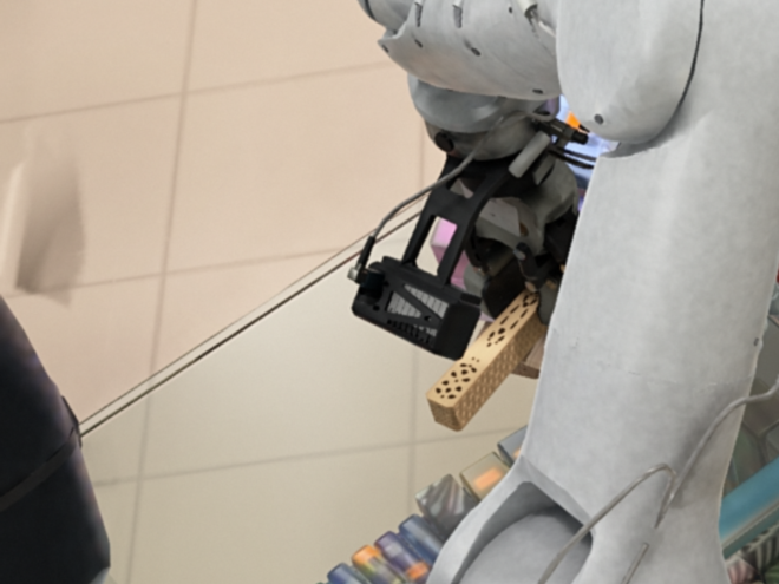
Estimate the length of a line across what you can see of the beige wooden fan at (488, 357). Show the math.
Real size ≈ 2.8 cm
Edge pixels: (473, 344), (508, 374)
Size in the image = √((508 - 473)² + (374 - 344)²) = 46 px
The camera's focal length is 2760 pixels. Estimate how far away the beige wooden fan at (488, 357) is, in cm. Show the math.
Depth = focal length · real size / size in the image = 2760 · 2.8 / 46 = 168.0 cm
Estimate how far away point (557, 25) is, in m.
1.20
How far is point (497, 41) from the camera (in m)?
1.32
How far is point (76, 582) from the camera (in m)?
1.01
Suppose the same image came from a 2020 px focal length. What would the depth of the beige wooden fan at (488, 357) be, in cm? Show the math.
Depth = focal length · real size / size in the image = 2020 · 2.8 / 46 = 123.0 cm
